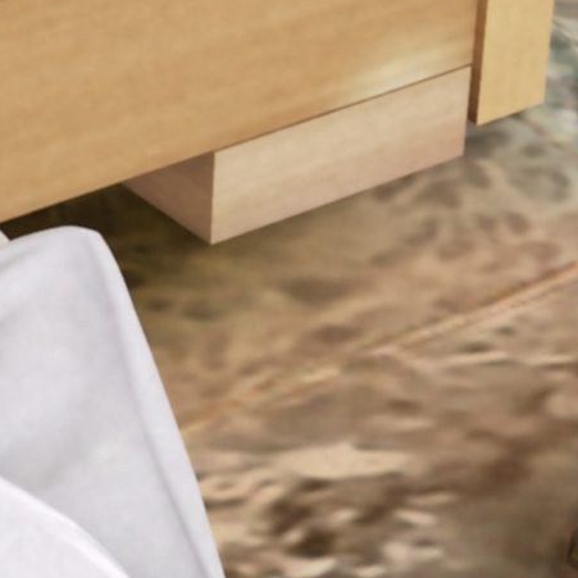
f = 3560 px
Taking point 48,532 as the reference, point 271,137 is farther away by 0.261 m.
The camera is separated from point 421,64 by 0.793 m.
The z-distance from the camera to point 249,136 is 0.768 m.
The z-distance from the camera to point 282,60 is 0.764 m.
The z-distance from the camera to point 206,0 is 0.742 m.
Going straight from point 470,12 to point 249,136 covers 0.064 m.
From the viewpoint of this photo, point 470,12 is 0.796 m away.
